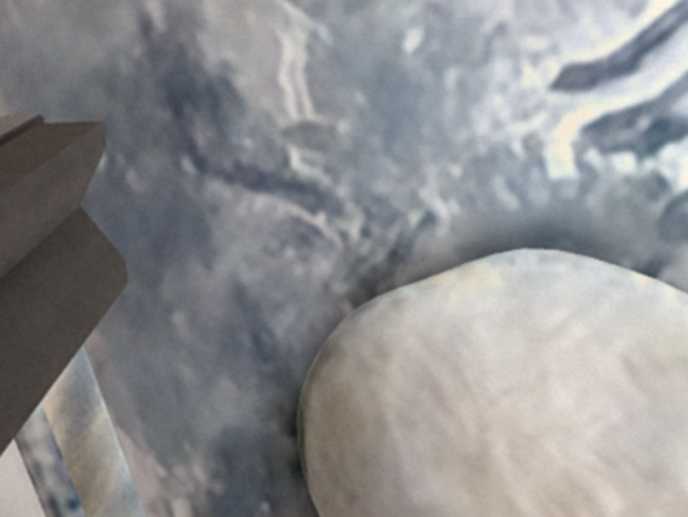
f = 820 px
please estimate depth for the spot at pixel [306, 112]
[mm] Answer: around 248 mm
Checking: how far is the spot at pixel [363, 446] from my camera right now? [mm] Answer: around 252 mm
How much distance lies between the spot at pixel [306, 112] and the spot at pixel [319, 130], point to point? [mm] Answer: around 7 mm
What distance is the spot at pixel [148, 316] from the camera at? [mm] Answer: around 285 mm
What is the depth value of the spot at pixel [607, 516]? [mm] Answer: around 228 mm
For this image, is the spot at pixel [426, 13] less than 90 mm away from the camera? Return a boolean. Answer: false
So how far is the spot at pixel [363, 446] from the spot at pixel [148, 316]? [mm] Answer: around 88 mm
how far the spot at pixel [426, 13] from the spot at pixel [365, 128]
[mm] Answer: around 38 mm
